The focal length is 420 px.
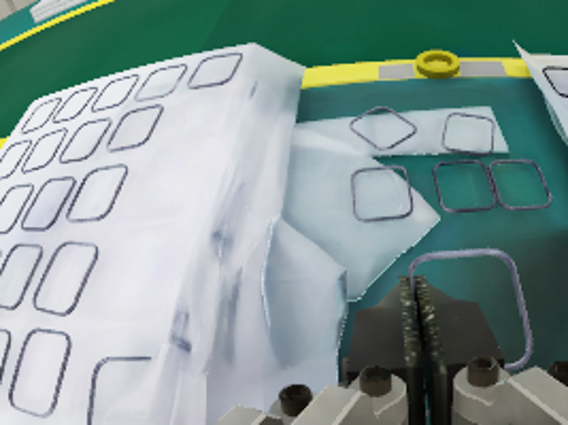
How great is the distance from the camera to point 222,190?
0.236 metres

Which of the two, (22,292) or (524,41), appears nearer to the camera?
(22,292)

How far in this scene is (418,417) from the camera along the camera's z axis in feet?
0.233

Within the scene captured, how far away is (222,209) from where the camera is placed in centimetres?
23.1

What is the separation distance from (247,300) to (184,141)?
106mm

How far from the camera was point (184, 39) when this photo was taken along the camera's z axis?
0.497 metres

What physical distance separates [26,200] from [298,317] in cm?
21.1

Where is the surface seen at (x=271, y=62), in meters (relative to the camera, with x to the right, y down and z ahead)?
(-0.014, -0.117, 0.320)

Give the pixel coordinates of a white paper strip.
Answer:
(477, 132)

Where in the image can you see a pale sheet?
[307,192]

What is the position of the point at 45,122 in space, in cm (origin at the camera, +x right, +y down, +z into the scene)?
(-21.4, -8.1, 33.4)

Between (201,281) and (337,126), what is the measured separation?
16.6 cm

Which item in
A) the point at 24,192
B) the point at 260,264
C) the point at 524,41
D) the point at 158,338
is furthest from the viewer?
the point at 524,41

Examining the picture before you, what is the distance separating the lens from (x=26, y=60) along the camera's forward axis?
2.216 ft

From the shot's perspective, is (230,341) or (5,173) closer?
(230,341)

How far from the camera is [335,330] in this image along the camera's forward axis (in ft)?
0.593

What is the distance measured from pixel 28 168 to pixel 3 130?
0.951ft

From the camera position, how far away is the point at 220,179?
23.7 centimetres

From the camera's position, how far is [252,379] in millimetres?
189
